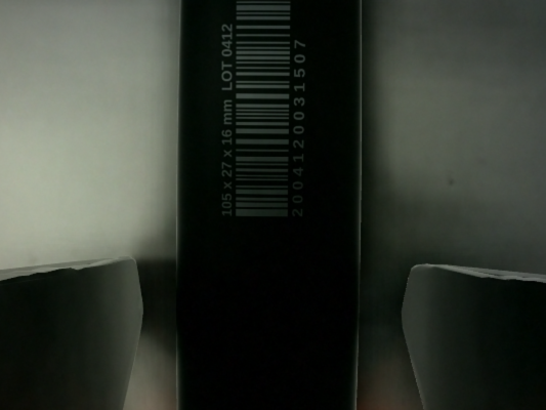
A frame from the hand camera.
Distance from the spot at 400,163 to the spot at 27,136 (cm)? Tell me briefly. Around 6cm, point to point.
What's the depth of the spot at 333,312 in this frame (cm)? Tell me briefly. 8cm from the camera.
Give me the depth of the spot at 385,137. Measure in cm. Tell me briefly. Somewhere near 9cm.
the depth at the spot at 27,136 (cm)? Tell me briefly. About 9cm.
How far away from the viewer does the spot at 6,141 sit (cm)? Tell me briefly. 9cm or so.
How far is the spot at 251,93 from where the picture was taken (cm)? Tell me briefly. 8cm.
